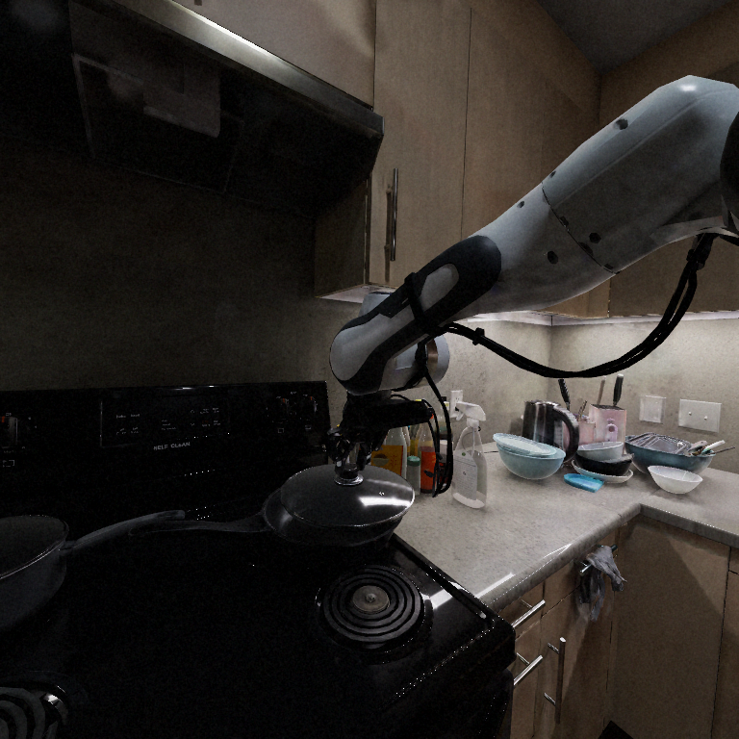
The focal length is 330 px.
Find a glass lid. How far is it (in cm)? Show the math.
Location: (301, 492)
Edge pixels: (280, 497), (414, 497)
Apparent size = 414 - 280 = 134 px
Real size ≈ 25.4 cm
Distance = focal length × real size / apparent size = 330 × 25.4 / 134 = 62.6 cm
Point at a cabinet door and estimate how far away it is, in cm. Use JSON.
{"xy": [499, 154], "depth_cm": 97.9}
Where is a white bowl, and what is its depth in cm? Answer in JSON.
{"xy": [677, 485], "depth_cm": 100.7}
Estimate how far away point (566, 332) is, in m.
1.72
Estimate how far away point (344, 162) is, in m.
0.82
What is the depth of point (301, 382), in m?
0.88
